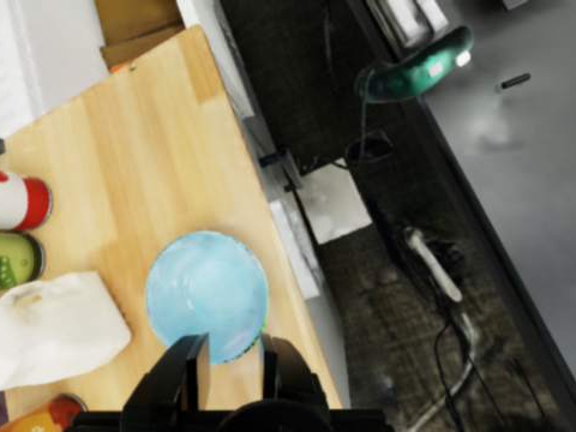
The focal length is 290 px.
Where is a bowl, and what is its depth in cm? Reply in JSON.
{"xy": [221, 267], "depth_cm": 18.1}
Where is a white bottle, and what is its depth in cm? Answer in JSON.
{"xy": [36, 348], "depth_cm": 14.3}
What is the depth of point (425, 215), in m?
0.656
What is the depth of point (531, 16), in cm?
17.9
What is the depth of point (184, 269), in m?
0.183
